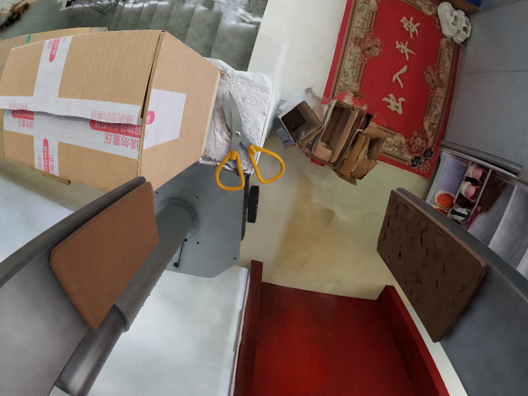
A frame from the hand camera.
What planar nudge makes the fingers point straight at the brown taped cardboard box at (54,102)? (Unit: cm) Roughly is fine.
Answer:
20 left and 7 up
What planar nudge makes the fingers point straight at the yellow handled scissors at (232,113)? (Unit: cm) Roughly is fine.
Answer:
6 left and 3 up
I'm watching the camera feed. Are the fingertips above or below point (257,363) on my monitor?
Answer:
above
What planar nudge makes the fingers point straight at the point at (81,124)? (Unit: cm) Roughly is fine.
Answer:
17 left and 4 up
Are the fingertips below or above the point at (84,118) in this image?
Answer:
below
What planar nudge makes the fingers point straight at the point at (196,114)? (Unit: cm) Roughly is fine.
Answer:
9 left and 4 up
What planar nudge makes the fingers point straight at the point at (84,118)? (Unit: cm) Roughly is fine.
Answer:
16 left and 4 up
